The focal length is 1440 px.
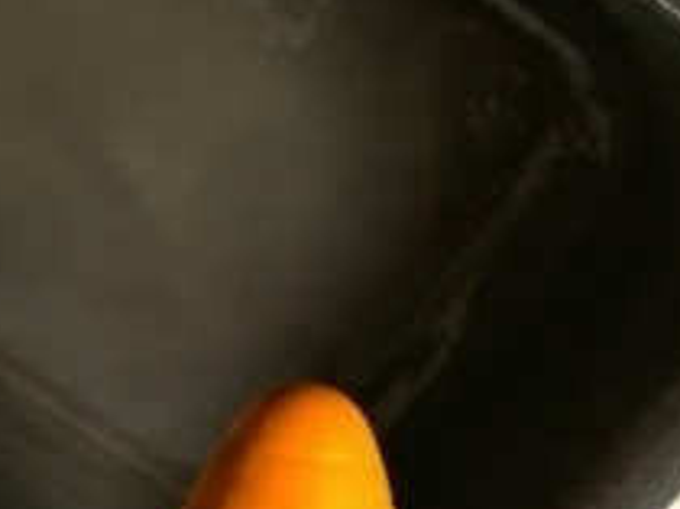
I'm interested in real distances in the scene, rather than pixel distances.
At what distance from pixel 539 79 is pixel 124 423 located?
10.5 centimetres

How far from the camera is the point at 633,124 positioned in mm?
247

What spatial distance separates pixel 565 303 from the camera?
24.8 centimetres

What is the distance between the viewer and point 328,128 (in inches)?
10.25

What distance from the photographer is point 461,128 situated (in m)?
0.26

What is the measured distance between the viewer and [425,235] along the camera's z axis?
0.27m

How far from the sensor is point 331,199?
0.27m

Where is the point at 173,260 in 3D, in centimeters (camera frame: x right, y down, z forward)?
(-3.1, 0.1, 27.1)

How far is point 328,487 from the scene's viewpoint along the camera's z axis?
0.556 ft

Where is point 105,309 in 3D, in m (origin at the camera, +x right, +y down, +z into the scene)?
(-0.045, 0.011, 0.276)

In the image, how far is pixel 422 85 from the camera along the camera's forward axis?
25.7cm

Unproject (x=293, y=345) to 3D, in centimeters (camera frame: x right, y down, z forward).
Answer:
(-0.9, 1.7, 27.5)

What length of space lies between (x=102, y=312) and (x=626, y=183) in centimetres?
10.2

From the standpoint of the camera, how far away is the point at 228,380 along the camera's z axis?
0.915ft
